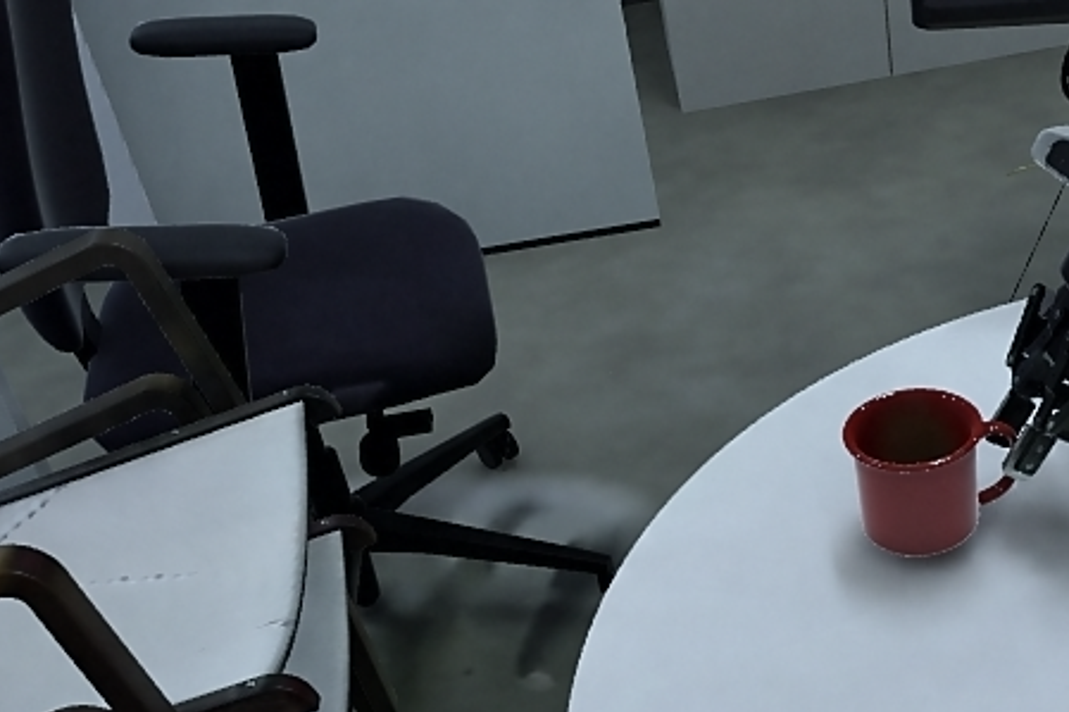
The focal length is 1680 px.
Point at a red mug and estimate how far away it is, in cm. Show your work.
Pixel: (920, 482)
Edge pixels: (918, 388), (953, 547)
Size in pixels = √((953 − 918)² + (547 − 388)²) = 163 px
Actual size ≈ 11.0 cm
Distance from the camera = focal length × actual size / size in pixels = 1680 × 11.0 / 163 = 113.4 cm
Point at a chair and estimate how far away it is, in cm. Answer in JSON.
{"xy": [201, 529], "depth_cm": 158.3}
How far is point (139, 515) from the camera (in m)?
1.613
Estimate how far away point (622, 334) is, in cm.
286.3
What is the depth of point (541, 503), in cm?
251.2
